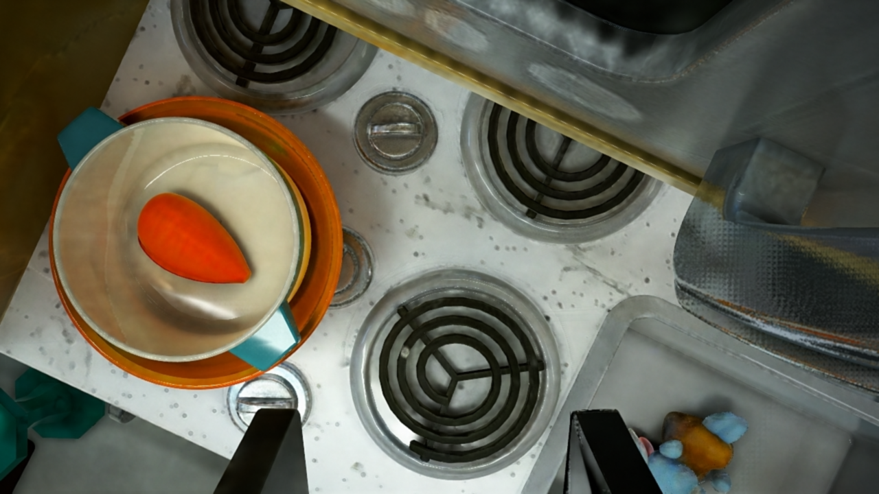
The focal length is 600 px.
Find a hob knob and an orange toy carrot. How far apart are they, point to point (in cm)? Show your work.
Hob knob: at (392, 122), depth ≈ 37.2 cm
Orange toy carrot: at (185, 244), depth ≈ 33.5 cm
Gap in the image plane ≈ 13.7 cm
Depth gap = 37.2 - 33.5 = 3.7 cm
Total distance = √(gap in the image plane² + depth gap²) = √(13.7² + 3.7²) = 14.2 cm
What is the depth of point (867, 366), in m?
0.059
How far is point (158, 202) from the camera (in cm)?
33.4
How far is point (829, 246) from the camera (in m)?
0.069
